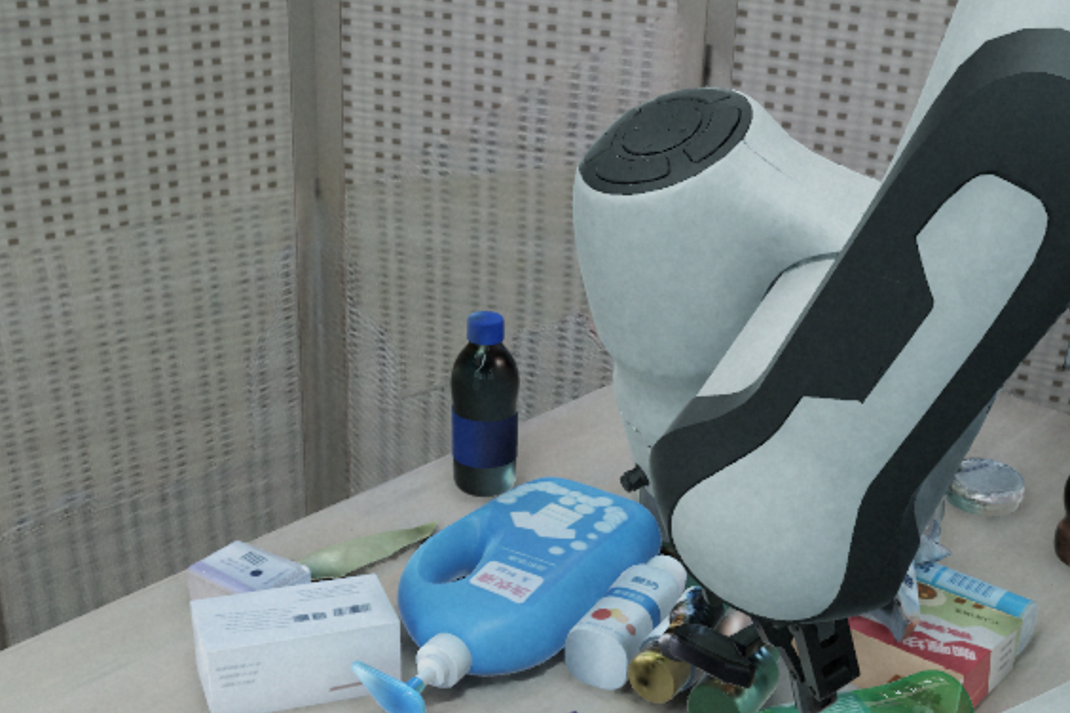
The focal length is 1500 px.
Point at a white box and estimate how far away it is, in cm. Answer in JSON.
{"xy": [272, 636], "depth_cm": 97.1}
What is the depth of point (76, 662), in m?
1.028
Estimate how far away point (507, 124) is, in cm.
176.7
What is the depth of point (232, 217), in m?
1.801
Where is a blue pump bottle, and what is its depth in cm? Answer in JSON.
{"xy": [570, 547], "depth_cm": 108.3}
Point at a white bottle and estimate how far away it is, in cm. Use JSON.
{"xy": [611, 619], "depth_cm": 103.0}
